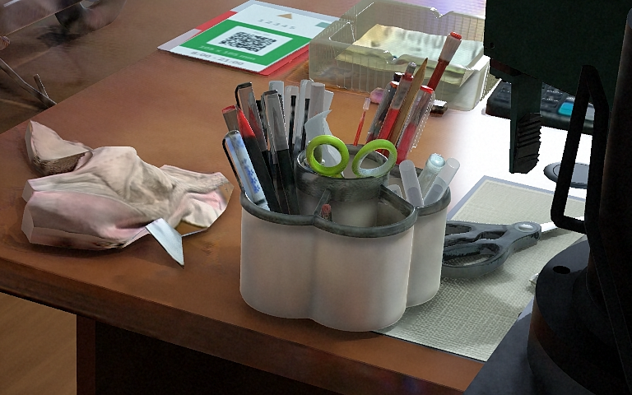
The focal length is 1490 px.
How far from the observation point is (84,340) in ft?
4.87

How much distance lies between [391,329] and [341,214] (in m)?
0.09

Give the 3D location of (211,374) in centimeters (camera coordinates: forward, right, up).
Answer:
(176.2, -12.4, -21.0)

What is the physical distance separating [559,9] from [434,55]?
535mm

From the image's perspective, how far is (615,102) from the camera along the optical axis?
496mm

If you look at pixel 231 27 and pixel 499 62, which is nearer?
pixel 499 62

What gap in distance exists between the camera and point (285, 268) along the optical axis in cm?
104.8

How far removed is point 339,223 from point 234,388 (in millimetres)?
811

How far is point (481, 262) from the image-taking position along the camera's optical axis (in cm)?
114.9

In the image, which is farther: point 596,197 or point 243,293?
point 243,293

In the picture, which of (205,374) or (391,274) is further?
(205,374)

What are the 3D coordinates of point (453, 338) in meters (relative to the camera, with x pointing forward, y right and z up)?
(1.062, 0.098, -0.101)

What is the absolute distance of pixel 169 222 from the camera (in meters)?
1.17

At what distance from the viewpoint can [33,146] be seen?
4.247 feet

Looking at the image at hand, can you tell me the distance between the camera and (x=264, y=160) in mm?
1074

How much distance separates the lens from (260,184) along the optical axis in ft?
3.49

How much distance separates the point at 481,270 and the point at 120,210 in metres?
0.28
